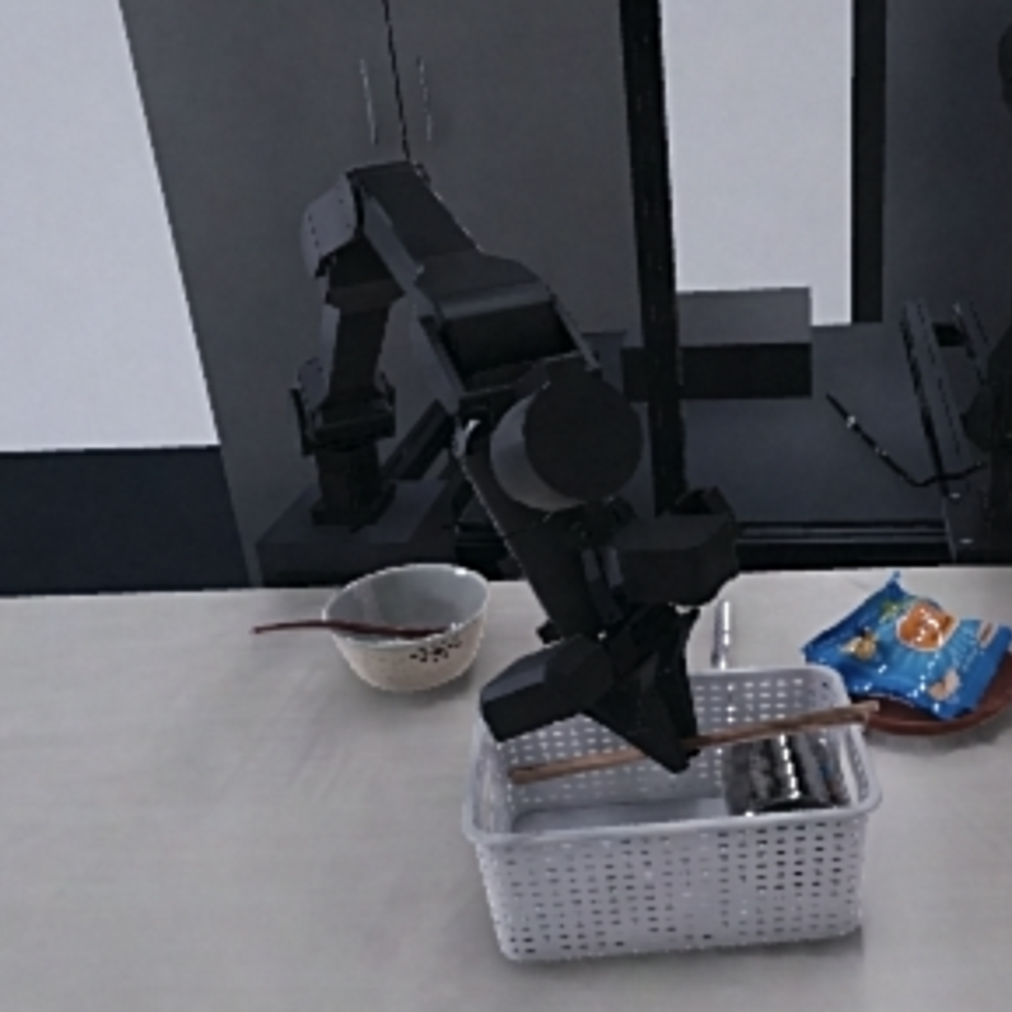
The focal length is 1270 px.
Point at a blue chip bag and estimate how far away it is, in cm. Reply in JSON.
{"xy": [933, 646], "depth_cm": 85.9}
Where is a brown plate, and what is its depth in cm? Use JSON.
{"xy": [992, 702], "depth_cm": 85.3}
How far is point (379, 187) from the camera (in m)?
0.757
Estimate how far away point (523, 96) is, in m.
2.264
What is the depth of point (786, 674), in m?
0.765
